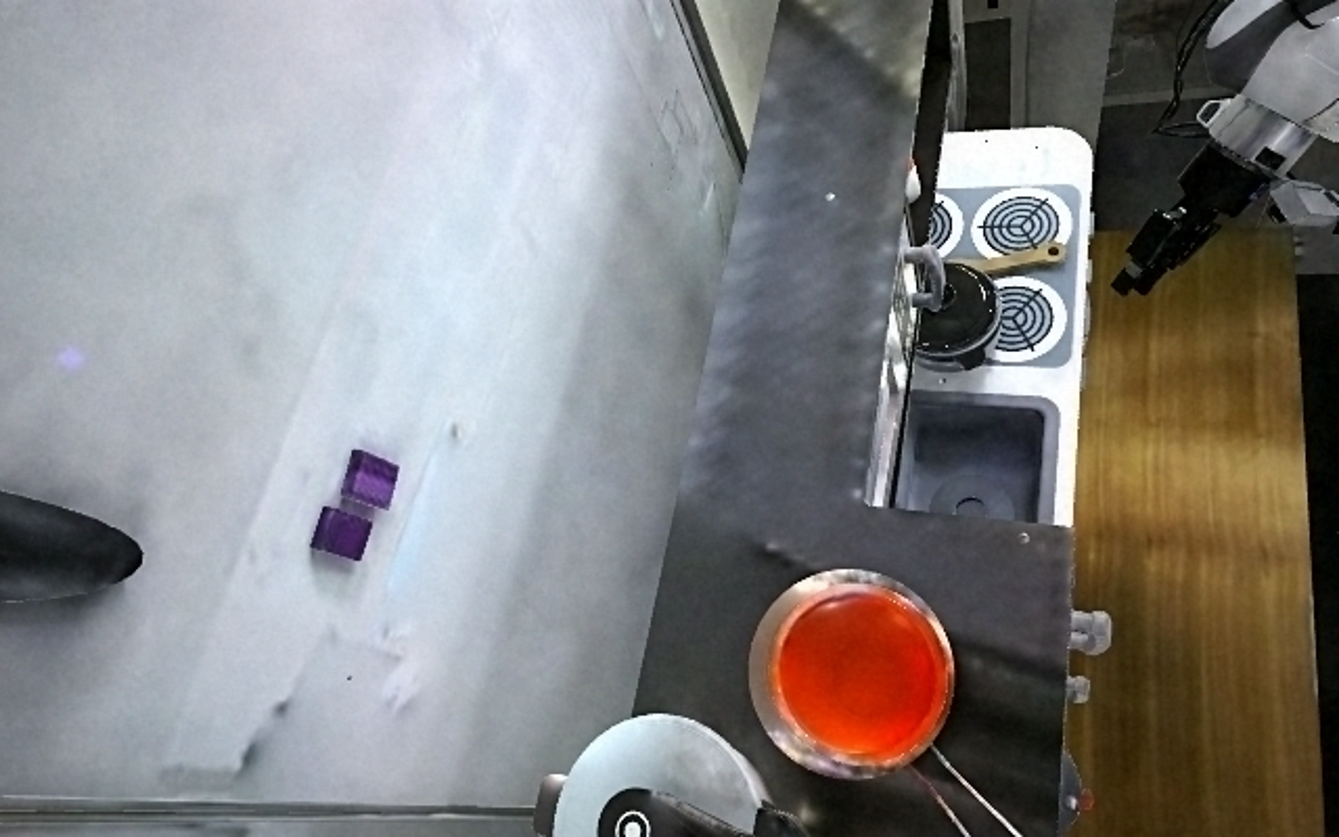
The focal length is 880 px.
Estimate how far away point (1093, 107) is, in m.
1.49
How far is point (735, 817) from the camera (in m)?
0.51
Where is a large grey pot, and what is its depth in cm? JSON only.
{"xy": [545, 804], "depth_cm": 56.6}
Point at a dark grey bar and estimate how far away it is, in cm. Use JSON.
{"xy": [72, 561], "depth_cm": 46.3}
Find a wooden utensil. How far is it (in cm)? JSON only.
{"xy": [994, 268], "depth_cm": 108.6}
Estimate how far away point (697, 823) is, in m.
0.50
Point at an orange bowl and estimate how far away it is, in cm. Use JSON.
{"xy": [888, 666], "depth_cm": 60.0}
